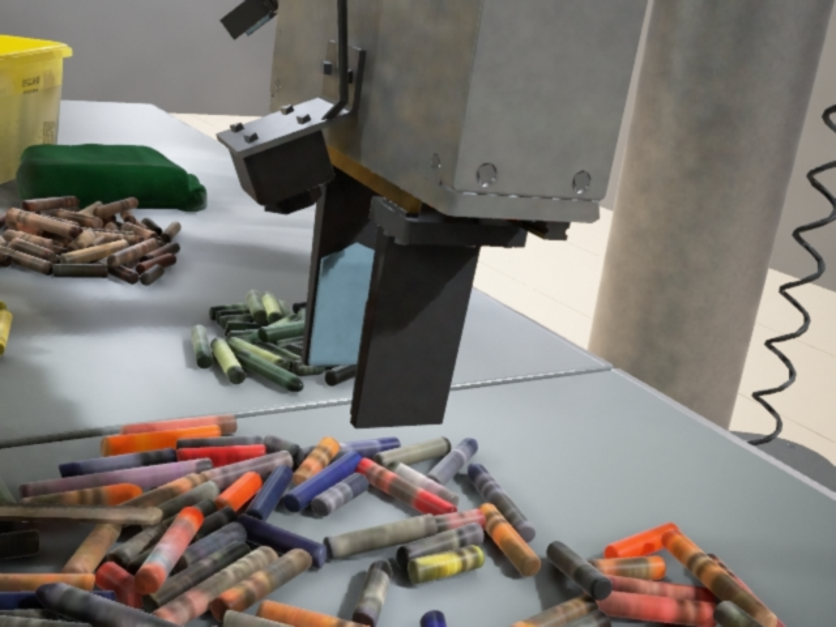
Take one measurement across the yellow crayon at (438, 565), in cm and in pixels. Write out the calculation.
Physical size ≈ 2.8 cm
Edges: (408, 573), (483, 554)
Apparent size = sqrt((483 - 408)^2 + (573 - 554)^2) = 77 px
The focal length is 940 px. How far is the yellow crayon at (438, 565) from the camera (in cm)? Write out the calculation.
Distance = focal length * physical size / apparent size = 940 * 2.8 / 77 = 34.2 cm
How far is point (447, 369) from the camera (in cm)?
29.2
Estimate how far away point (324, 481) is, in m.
0.360
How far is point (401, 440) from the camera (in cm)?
41.7
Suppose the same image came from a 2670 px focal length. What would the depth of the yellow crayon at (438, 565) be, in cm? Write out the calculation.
Distance = focal length * physical size / apparent size = 2670 * 2.8 / 77 = 97.1 cm
